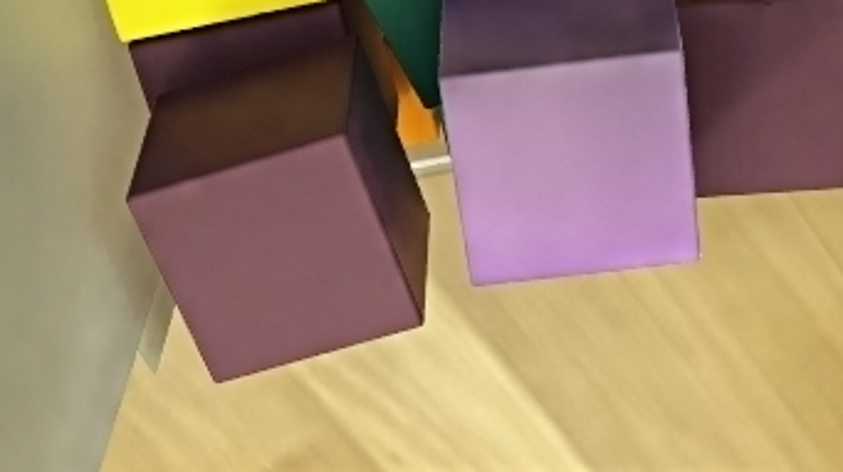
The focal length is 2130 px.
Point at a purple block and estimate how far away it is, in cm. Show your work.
Pixel: (532, 129)
Opposite edges: (447, 136), (687, 106)
Apparent span = √((687 − 447)² + (136 − 106)²) = 242 px
Real span ≈ 2.5 cm
Distance = focal length × real span ÷ apparent span = 2130 × 2.5 ÷ 242 = 22.0 cm
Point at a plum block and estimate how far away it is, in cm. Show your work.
Pixel: (238, 218)
Opposite edges: (235, 71), (322, 353)
Apparent span = √((322 − 235)² + (353 − 71)²) = 295 px
Real span ≈ 3.4 cm
Distance = focal length × real span ÷ apparent span = 2130 × 3.4 ÷ 295 = 24.5 cm
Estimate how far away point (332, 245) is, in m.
0.23
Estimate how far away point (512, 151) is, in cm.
22.2
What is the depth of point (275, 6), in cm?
24.0
